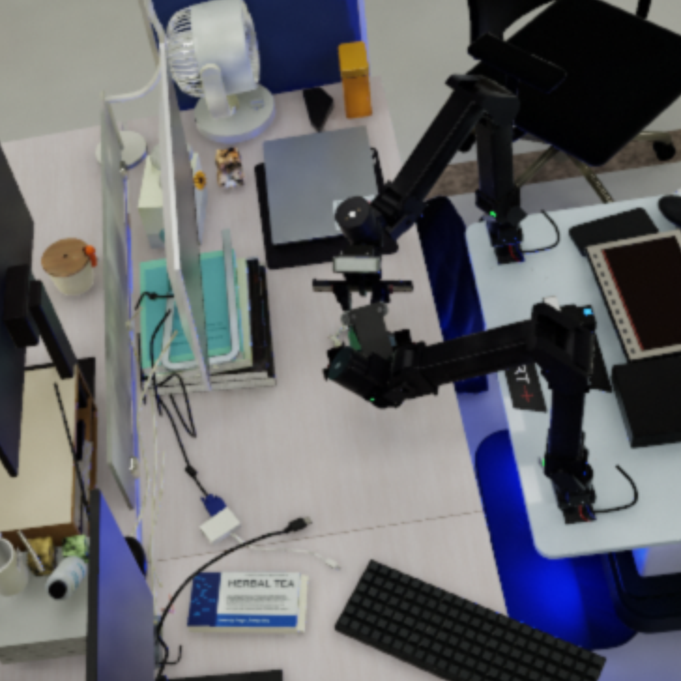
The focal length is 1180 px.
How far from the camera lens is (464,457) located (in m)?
2.088

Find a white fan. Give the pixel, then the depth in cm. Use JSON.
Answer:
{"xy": [236, 96], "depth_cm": 269.0}

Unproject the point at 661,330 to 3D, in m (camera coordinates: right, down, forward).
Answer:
(0.593, -0.017, 2.235)

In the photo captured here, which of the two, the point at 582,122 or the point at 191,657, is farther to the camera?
the point at 582,122

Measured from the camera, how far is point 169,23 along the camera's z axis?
251.0 cm

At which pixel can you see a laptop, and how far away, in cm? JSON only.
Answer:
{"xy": [294, 186], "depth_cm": 251.3}

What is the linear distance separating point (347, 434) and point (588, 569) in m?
0.866

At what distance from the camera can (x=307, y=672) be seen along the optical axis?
73.41 inches

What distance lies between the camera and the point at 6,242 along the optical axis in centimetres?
200.3

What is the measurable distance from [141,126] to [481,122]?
3.026ft

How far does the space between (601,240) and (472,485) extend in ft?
2.133

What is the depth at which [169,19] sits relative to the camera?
8.362ft

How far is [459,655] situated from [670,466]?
0.547 meters

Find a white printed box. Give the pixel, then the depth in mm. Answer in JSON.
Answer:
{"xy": [225, 595], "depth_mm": 1934}

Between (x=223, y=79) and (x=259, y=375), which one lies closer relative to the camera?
(x=259, y=375)

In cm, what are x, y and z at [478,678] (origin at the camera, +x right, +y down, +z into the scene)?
(21.2, 52.1, 181.0)

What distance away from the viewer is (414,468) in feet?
6.832

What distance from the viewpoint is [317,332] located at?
229.2cm

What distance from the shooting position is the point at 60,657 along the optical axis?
191.4 cm

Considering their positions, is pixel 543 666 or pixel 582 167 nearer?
pixel 543 666

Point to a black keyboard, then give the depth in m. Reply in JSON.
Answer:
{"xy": [395, 625], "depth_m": 1.874}

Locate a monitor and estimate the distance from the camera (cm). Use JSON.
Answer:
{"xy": [178, 259], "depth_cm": 177.2}
